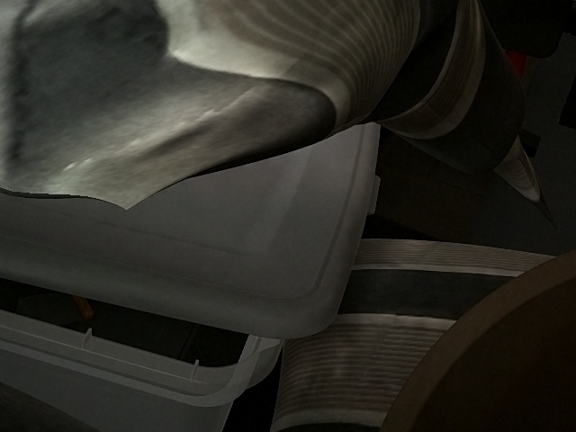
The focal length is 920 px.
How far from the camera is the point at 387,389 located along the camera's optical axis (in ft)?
1.748

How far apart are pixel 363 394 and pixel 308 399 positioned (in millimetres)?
34

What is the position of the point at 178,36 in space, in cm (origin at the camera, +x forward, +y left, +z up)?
(25.3, 3.0, 5.0)

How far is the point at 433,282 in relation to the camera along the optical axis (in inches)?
24.71

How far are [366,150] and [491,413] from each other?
1.113ft

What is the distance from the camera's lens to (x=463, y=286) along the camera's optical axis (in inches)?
24.38

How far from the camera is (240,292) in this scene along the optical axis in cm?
55.6

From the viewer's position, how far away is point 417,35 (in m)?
0.303

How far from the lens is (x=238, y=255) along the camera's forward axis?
0.590 meters

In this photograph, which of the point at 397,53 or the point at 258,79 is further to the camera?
the point at 397,53

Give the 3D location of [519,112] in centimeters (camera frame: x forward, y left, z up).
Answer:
(49.8, -12.6, 5.6)

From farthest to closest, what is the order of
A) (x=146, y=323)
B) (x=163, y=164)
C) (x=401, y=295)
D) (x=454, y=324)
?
1. (x=146, y=323)
2. (x=401, y=295)
3. (x=454, y=324)
4. (x=163, y=164)

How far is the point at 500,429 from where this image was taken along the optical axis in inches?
17.99

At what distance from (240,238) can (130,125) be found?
15.05 inches

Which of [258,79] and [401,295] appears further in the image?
[401,295]

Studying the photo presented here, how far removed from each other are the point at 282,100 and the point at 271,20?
31mm

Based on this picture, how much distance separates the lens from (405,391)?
0.418 m

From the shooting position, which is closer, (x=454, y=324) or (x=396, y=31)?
(x=396, y=31)

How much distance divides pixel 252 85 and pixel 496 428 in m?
0.276

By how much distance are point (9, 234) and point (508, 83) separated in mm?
311

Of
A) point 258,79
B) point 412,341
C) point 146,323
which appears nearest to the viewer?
point 258,79

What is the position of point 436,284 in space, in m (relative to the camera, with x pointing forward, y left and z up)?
(0.623, -0.101, -0.047)

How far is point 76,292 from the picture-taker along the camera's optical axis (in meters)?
0.554
